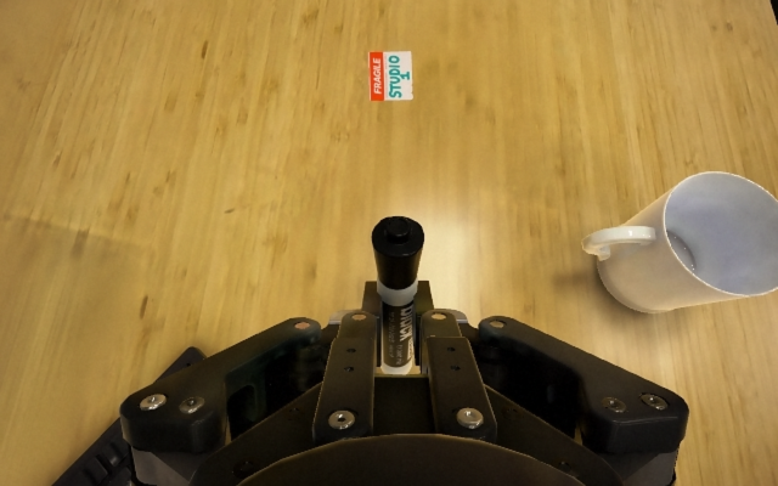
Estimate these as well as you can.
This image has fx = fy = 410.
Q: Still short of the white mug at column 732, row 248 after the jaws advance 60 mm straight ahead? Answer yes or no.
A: Yes.
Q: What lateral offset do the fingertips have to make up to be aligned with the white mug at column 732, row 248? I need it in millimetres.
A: 215 mm right.
